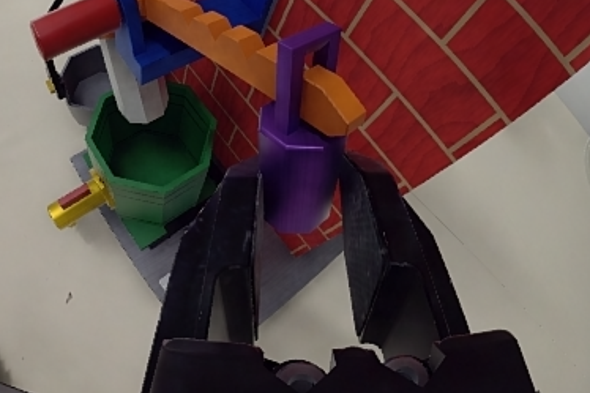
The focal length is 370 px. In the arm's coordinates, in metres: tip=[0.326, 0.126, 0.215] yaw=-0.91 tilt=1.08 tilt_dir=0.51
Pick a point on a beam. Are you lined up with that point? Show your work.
Beam: pixel (166, 7)
Going straight down, the gripper lands at: (220, 248)
Offset right in the image ≈ -0.044 m
Offset up in the image ≈ 0.029 m
Image right, in the arm's axes = (cos(yaw), sin(yaw)) = (cos(-0.91), sin(-0.91)) = (0.614, -0.790)
Image up, in the arm's axes = (-sin(yaw), cos(yaw)) = (0.790, 0.614)
Move = offset right * image right + offset up * image up = -0.044 * (0.614, -0.790) + 0.029 * (0.790, 0.614) = (-0.004, 0.053) m
Target = tip + move = (0.326, 0.126) + (-0.004, 0.053) = (0.322, 0.179) m
Length of the move = sqrt((-0.004)^2 + 0.053^2) = 0.053 m
Lined up (within 0.02 m)? 0.053 >= 0.02, so no
